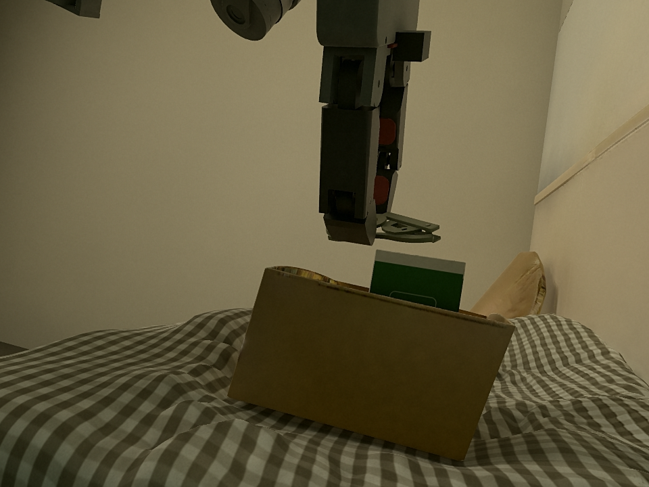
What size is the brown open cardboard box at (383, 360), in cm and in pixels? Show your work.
Actual span ≈ 18.0 cm
Opposite edges: (248, 323), (490, 390)
Apparent span = √((490 - 248)² + (390 - 323)²) = 251 px
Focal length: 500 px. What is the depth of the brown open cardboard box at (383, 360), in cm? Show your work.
Distance = focal length × actual span / apparent span = 500 × 18.0 / 251 = 35.9 cm
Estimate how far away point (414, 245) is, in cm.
218.1
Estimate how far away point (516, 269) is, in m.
1.54
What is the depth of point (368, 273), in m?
2.25
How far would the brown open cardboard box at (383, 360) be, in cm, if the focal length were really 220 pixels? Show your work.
Distance = focal length × actual span / apparent span = 220 × 18.0 / 251 = 15.8 cm
